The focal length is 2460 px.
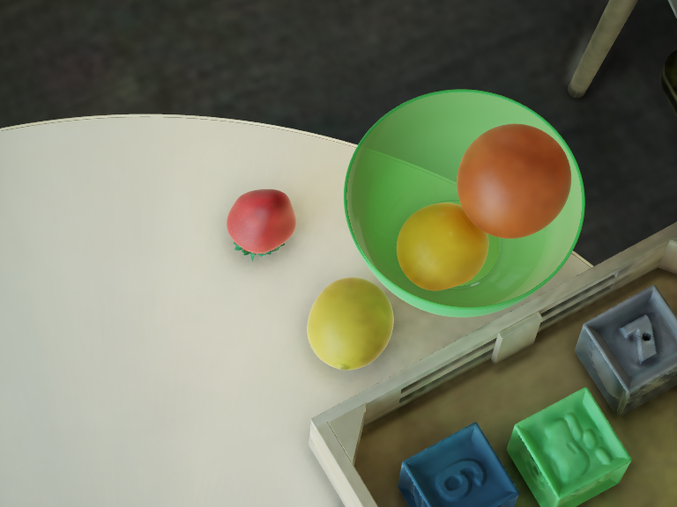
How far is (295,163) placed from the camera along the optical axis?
165.6cm

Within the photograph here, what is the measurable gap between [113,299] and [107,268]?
0.89 inches

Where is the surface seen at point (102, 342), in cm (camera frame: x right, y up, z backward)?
(-15.4, -5.8, -160.4)

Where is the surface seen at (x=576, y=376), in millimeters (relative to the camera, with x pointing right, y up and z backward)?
(156, -80, -1601)

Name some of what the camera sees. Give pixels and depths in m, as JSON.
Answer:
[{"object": "chair", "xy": [603, 38], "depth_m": 2.690}, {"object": "yellow lemon", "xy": [348, 321], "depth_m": 1.558}, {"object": "red fruit", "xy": [256, 231], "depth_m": 1.591}, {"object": "green block", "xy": [555, 455], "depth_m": 1.525}, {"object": "yellow orange fruit", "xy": [446, 262], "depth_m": 1.576}, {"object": "gray block", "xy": [615, 339], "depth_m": 1.557}]

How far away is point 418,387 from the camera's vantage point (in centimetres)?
157.1

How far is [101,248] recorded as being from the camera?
1628 mm

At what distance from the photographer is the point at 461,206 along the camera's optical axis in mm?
1596

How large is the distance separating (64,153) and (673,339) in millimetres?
426

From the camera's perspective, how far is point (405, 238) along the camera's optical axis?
159.0 centimetres

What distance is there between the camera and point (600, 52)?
107.24 inches

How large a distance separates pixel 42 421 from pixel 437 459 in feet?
0.852

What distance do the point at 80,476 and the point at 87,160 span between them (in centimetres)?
22.1

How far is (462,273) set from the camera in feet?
5.191

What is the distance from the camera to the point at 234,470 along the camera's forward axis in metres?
1.576
